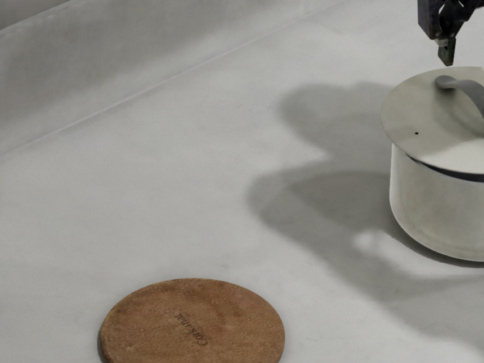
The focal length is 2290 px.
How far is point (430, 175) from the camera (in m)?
2.353
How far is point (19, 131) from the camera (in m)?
2.539
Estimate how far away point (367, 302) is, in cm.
234.8
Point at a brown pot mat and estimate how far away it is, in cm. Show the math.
Position in the image: (218, 324)
Opposite edges: (99, 339), (285, 339)
Apparent span = 285 - 99 = 186 px
True span ~ 18.4 cm
Depth = focal length * true span / apparent span = 2290 * 18.4 / 186 = 226.5 cm
